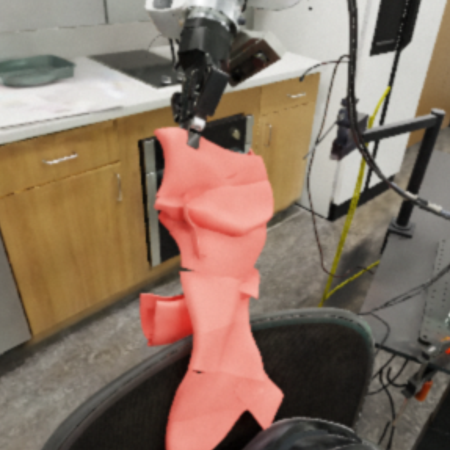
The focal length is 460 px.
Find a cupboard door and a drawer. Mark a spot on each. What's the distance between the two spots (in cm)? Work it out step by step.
Cupboard door: pixel (54, 279), depth ≈ 168.0 cm
Drawer: pixel (2, 179), depth ≈ 136.8 cm
Difference in the image plane ≈ 29.9 cm
Depth difference = 168.0 - 136.8 = 31.2 cm
Total distance = sqrt(difference in the image plane^2 + depth difference^2) = sqrt(29.9^2 + 31.2^2) = 43.2 cm
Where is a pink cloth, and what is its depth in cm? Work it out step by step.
Position in the image: (207, 215)
Edge pixels: (200, 141), (216, 445)
Span in pixels = sqrt((216 - 200)^2 + (445 - 141)^2) = 304 px
True span ≈ 42.9 cm
Depth = focal length * true span / span in pixels = 460 * 42.9 / 304 = 64.9 cm
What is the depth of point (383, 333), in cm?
100.4
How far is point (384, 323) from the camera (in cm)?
98.7
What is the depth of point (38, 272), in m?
1.61
